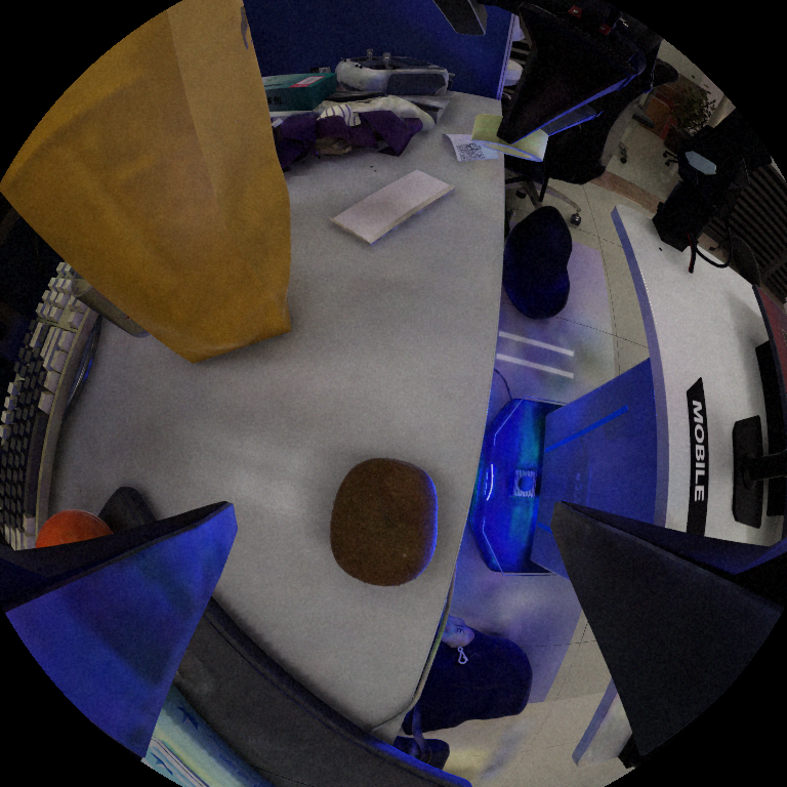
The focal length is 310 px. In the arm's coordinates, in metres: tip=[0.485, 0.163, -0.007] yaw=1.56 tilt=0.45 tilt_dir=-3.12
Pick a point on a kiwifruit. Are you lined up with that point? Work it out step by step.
Kiwifruit: at (401, 522)
Spot straight below the gripper: (395, 505)
Gap right in the picture ≈ 0.002 m
Gap up in the picture ≈ -0.008 m
Picture right, in the arm's axes = (cos(yaw), sin(yaw)) = (cos(1.56), sin(1.56)) = (0.011, 1.000)
Picture up, in the arm's axes = (-sin(yaw), cos(yaw)) = (-1.000, 0.011)
Move = gap right * picture right + gap up * picture up = 0.002 * (0.011, 1.000) + (-0.008) * (-1.000, 0.011) = (0.008, 0.002) m
Goal = tip + move = (0.485, 0.163) + (0.008, 0.002) = (0.493, 0.165) m
Length of the move = sqrt(0.008^2 + 0.002^2) = 0.008 m
Lined up (within 0.02 m)? 0.008 < 0.02, so yes
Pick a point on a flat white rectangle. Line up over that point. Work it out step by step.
Flat white rectangle: at (406, 194)
Spot straight below the gripper: (395, 505)
Gap right in the picture ≈ 0.011 m
Gap up in the picture ≈ 0.276 m
Picture right, in the arm's axes = (cos(yaw), sin(yaw)) = (cos(1.56), sin(1.56)) = (0.011, 1.000)
Picture up, in the arm's axes = (-sin(yaw), cos(yaw)) = (-1.000, 0.011)
Move = gap right * picture right + gap up * picture up = 0.011 * (0.011, 1.000) + 0.276 * (-1.000, 0.011) = (-0.276, 0.014) m
Goal = tip + move = (0.485, 0.163) + (-0.276, 0.014) = (0.209, 0.177) m
Length of the move = sqrt((-0.276)^2 + 0.014^2) = 0.276 m
Already lined up (within 0.02 m)? 0.276 >= 0.02, so no
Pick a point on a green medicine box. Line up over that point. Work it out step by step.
Green medicine box: at (312, 95)
Spot straight below the gripper: (395, 505)
Gap right in the picture ≈ -0.091 m
Gap up in the picture ≈ 0.394 m
Picture right, in the arm's axes = (cos(yaw), sin(yaw)) = (cos(1.56), sin(1.56)) = (0.011, 1.000)
Picture up, in the arm's axes = (-sin(yaw), cos(yaw)) = (-1.000, 0.011)
Move = gap right * picture right + gap up * picture up = -0.091 * (0.011, 1.000) + 0.394 * (-1.000, 0.011) = (-0.395, -0.087) m
Goal = tip + move = (0.485, 0.163) + (-0.395, -0.087) = (0.090, 0.076) m
Length of the move = sqrt((-0.395)^2 + (-0.087)^2) = 0.404 m
Already lined up (within 0.02 m)? 0.404 >= 0.02, so no
